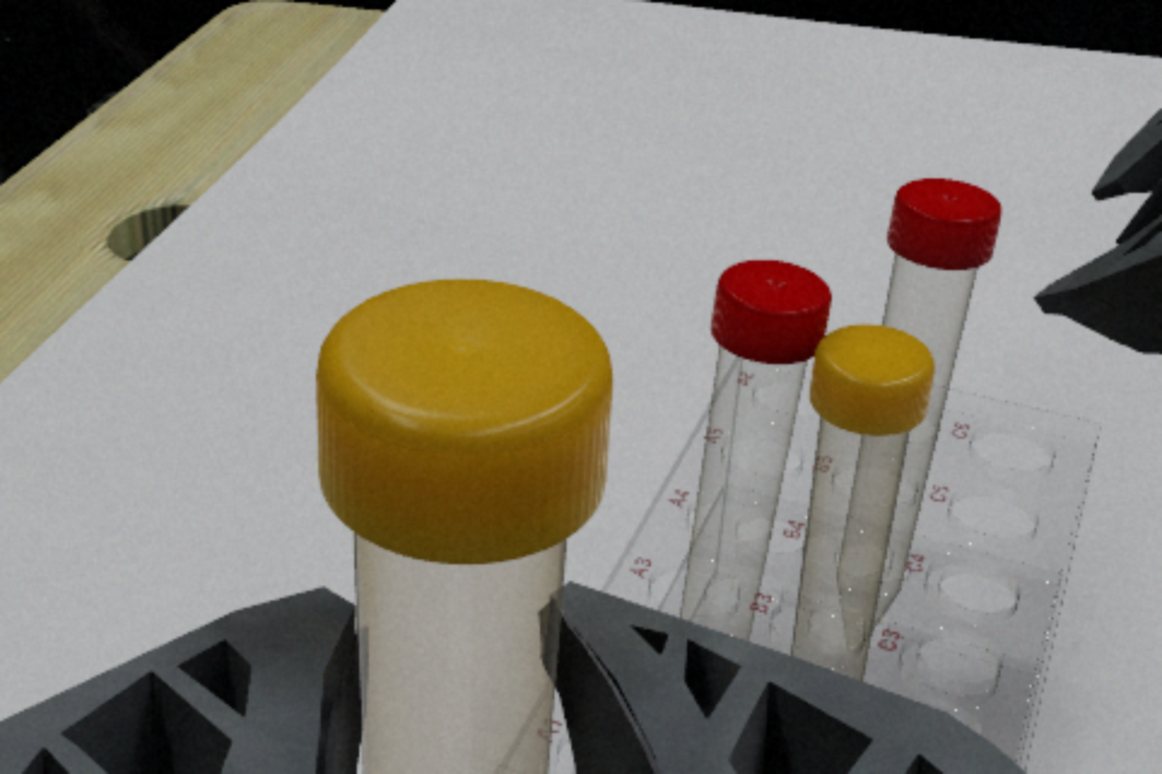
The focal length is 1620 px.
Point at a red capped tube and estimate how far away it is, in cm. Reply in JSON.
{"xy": [770, 411], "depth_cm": 30.3}
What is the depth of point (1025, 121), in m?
0.65
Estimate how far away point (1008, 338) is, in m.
0.51
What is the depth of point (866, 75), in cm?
69.0
